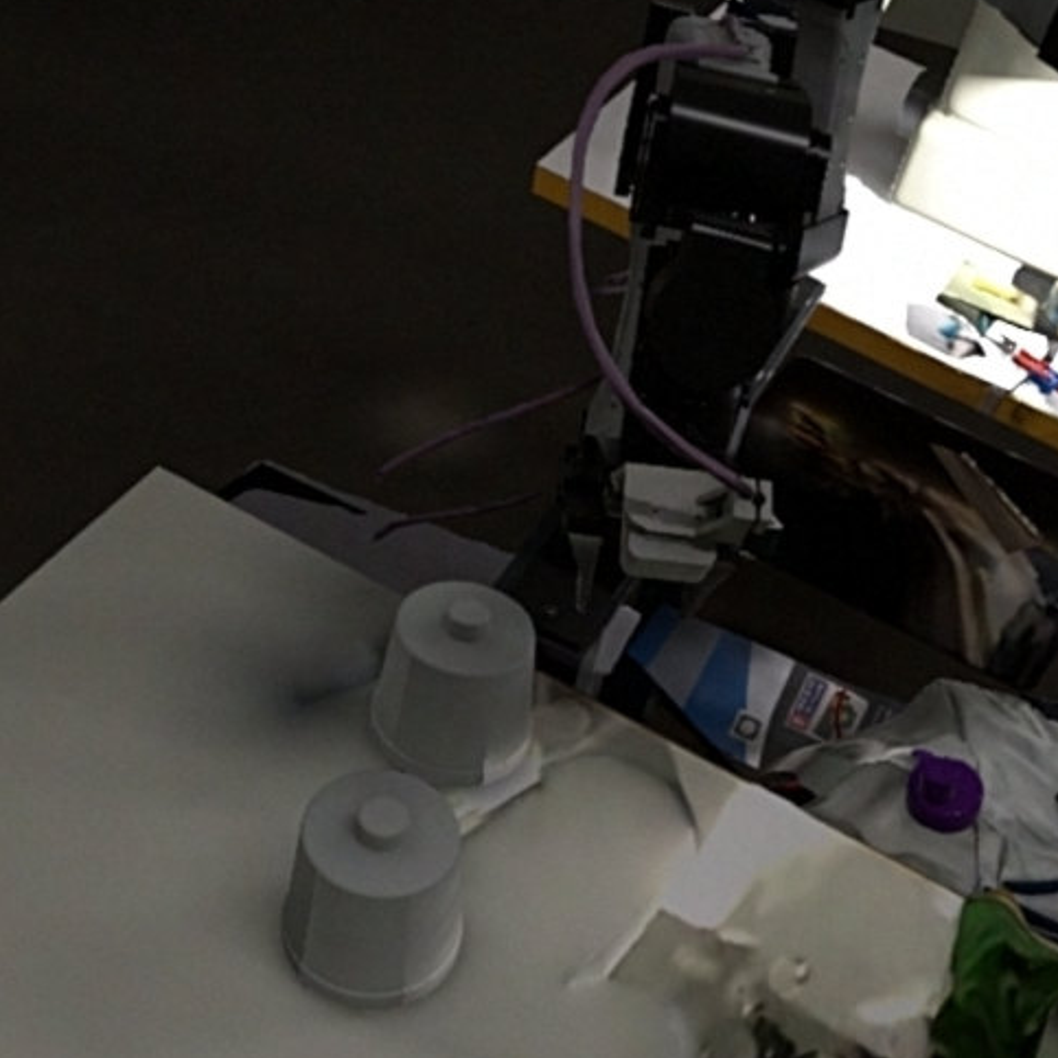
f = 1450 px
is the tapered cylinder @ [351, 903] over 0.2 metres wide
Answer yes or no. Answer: No
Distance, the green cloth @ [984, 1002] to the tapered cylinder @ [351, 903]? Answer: About 0.476 metres
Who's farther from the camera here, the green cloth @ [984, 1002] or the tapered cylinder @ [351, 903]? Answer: The green cloth
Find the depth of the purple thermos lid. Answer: About 1.227 metres
